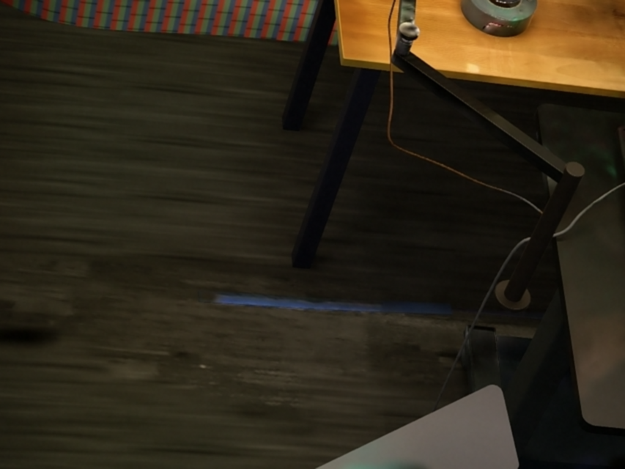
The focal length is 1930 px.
Say the depth of the spot at pixel (268, 204). In cm, please.
Its depth is about 427 centimeters.
So how far away from us is the spot at pixel (363, 88) in this picture? In cm, please.
Roughly 374 centimeters.
Work out how far the spot at pixel (363, 88) is from the spot at pixel (534, 385). In cm, please.
About 66 centimeters apart.
